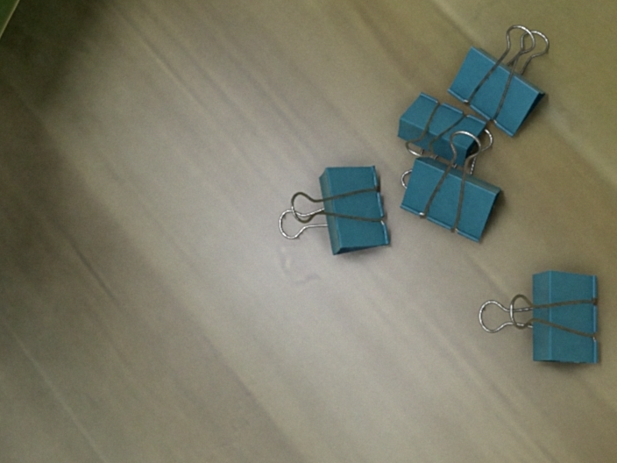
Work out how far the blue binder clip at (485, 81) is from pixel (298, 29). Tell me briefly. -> That's roughly 11.3 centimeters.
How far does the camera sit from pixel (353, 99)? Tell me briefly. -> That's 54.8 centimeters.
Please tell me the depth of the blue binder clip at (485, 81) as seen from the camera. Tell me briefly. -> Somewhere near 52.0 centimeters.
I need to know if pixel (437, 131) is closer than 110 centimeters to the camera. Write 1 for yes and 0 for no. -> 1
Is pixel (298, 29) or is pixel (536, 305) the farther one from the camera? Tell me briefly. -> It would be pixel (298, 29).
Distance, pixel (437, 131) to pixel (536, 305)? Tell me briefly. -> I get 10.4 centimeters.
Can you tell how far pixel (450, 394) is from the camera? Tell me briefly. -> Close to 51.3 centimeters.
